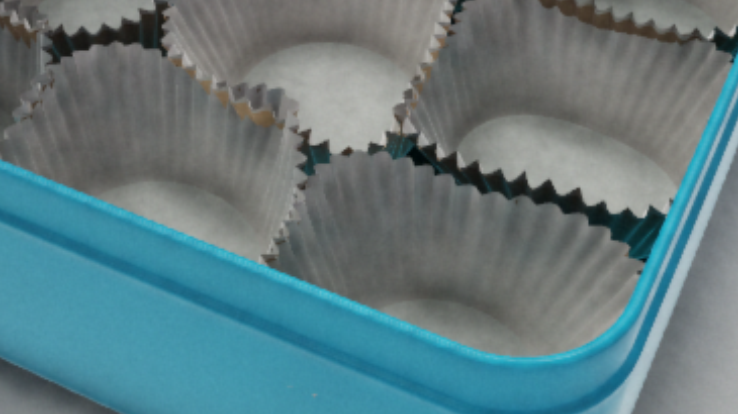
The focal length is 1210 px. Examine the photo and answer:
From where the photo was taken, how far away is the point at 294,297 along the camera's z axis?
0.178m

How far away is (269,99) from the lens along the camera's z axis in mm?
245

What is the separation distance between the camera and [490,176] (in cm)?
23.1

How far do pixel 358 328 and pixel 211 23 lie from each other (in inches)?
4.86

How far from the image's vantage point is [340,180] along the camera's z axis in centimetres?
23.5

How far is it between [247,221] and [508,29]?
75 millimetres

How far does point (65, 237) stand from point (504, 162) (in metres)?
0.112

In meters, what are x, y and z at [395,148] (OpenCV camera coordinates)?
(0.006, -0.013, 0.263)

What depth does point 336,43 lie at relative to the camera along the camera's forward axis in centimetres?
30.0

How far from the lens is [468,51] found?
0.897 ft

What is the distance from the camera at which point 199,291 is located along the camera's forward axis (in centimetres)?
18.9

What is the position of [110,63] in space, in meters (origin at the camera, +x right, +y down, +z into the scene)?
(-0.055, -0.031, 0.256)

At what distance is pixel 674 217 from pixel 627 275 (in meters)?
0.034

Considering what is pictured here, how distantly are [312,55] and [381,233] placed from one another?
73 millimetres

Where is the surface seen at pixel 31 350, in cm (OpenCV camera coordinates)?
(-6.4, 2.7, 23.0)

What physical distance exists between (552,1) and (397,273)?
74 mm

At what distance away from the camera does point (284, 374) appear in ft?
0.632

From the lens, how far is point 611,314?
8.69 inches
